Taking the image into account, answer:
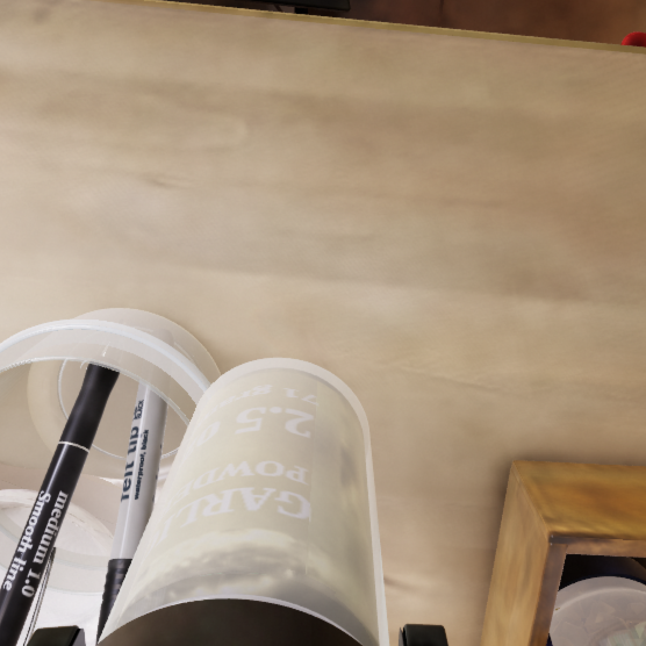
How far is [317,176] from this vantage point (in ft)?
0.821

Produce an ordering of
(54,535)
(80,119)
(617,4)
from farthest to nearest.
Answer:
(617,4), (80,119), (54,535)

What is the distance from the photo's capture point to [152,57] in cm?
23.8

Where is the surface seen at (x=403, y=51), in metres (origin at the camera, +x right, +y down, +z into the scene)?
(0.028, -0.095, 0.237)

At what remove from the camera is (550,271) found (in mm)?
261

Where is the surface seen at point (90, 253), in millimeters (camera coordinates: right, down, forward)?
(-89, -26, 260)

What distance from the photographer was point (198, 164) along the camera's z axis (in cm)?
24.9

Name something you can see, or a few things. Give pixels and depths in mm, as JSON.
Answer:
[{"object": "black pen", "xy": [94, 392], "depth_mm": 244}]

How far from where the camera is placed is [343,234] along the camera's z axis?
257 millimetres

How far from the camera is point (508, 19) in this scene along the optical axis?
105.7 centimetres

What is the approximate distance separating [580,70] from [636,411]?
0.138 metres

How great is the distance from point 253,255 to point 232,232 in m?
0.011

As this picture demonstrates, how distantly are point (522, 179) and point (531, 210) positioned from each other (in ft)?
0.041

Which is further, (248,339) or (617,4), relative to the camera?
(617,4)

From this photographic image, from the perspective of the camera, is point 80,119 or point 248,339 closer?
point 80,119

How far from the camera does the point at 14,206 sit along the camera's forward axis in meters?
0.254

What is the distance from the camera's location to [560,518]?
9.75 inches

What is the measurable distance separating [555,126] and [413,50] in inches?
2.29
